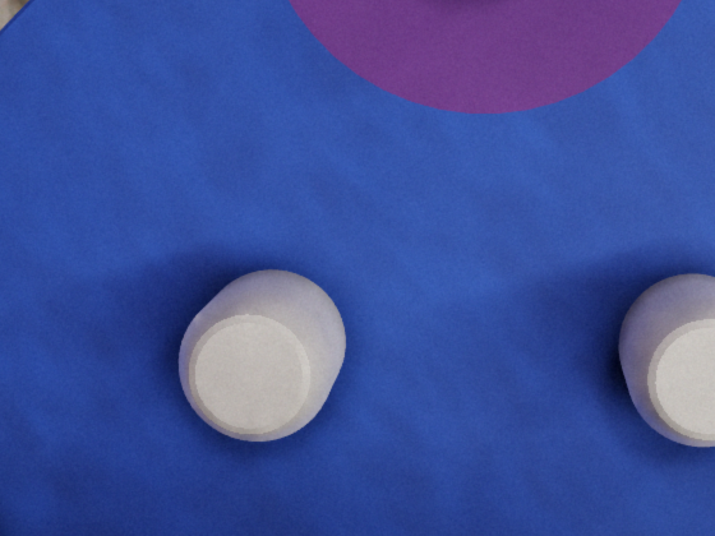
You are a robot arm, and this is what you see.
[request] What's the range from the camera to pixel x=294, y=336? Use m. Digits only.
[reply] 0.089
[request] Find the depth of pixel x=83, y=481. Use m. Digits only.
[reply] 0.101
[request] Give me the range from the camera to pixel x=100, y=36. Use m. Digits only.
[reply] 0.096
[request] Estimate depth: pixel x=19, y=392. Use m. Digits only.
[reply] 0.101
